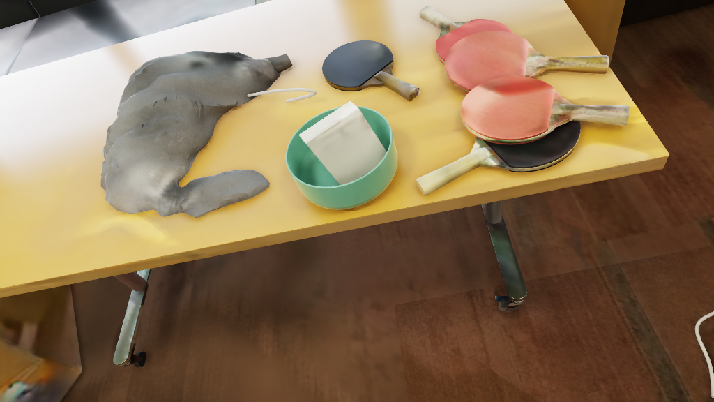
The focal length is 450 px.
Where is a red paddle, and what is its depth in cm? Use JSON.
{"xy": [524, 114], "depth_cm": 70.3}
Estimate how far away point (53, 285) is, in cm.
80.1
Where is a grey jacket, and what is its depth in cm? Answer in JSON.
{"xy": [175, 93], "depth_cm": 87.2}
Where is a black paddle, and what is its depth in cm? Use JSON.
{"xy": [543, 153], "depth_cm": 66.9}
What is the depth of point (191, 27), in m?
1.212
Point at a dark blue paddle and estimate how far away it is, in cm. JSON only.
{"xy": [369, 59], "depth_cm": 91.0}
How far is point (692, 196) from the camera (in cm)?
139.7
